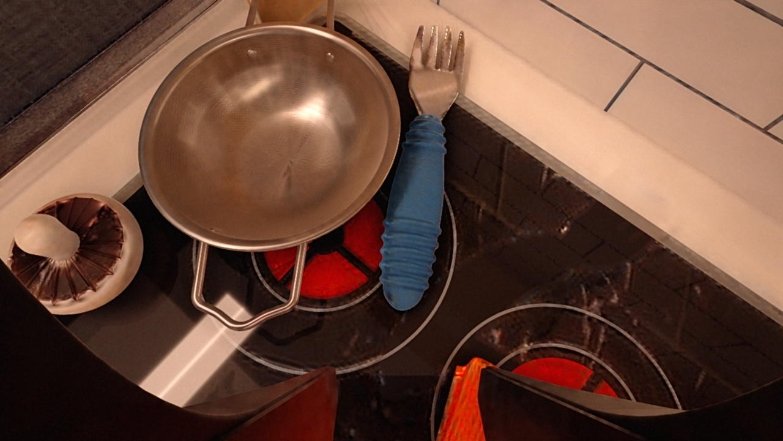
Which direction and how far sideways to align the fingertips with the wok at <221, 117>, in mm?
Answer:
79 mm left
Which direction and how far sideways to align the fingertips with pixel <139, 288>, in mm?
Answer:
105 mm left
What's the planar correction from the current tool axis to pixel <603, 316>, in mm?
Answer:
78 mm right, then 25 mm down
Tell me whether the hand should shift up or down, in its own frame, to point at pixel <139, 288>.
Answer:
down
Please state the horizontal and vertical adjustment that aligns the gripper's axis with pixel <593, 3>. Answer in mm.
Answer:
73 mm right, then 80 mm up
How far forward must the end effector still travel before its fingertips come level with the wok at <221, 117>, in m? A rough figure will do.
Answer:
~0.11 m
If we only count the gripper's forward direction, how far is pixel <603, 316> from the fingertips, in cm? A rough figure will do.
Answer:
~5 cm
